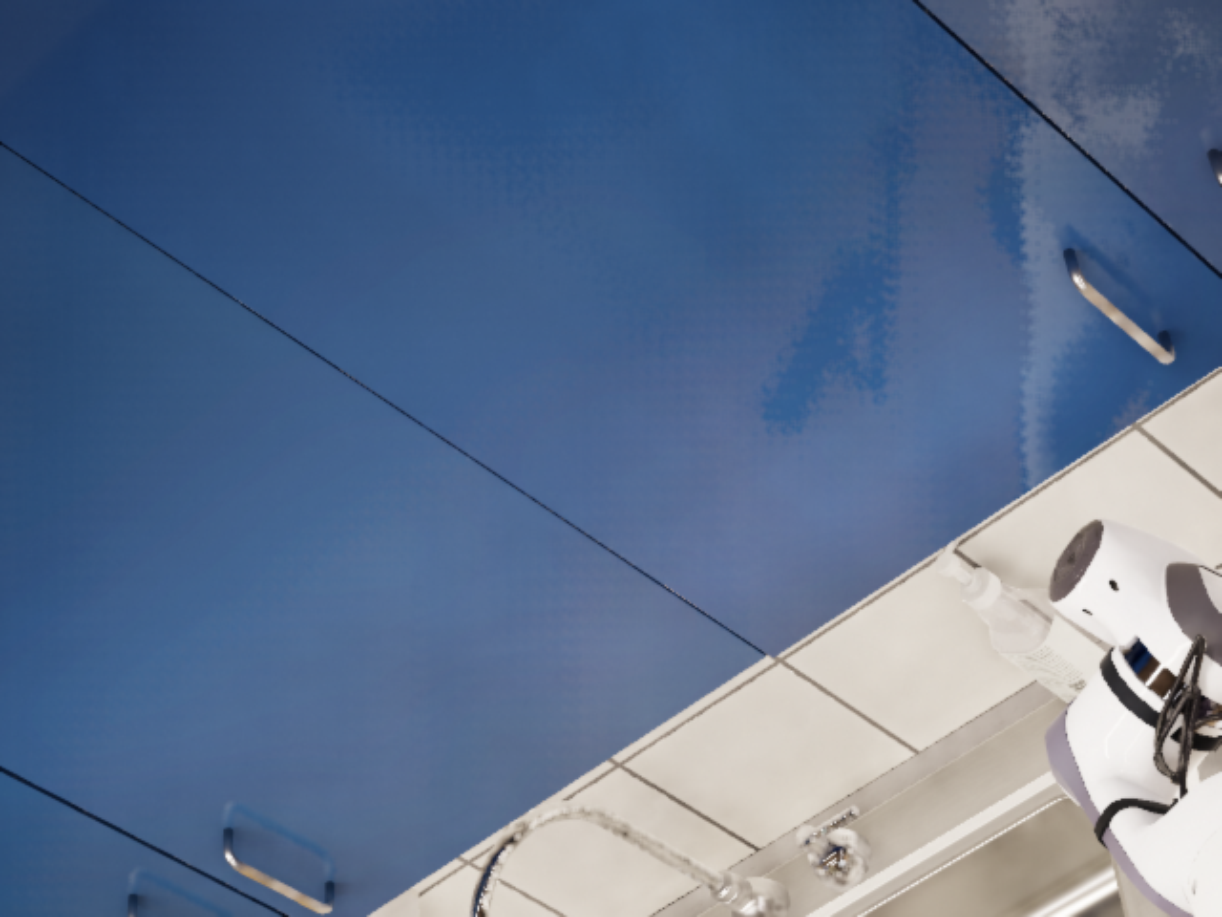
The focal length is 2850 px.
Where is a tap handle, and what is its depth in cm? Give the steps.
Pixel: (812, 843)
Opposite edges: (803, 849), (840, 812)
Span in pixels = sqrt((840 - 803)^2 + (849 - 812)^2) = 52 px
Physical span ≈ 5.1 cm
Distance = focal length * physical span / span in pixels = 2850 * 5.1 / 52 = 279.5 cm
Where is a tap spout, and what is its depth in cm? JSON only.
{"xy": [610, 824], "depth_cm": 262.5}
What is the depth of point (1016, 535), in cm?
250.7
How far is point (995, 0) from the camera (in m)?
1.63
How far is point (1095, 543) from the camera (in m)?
2.04
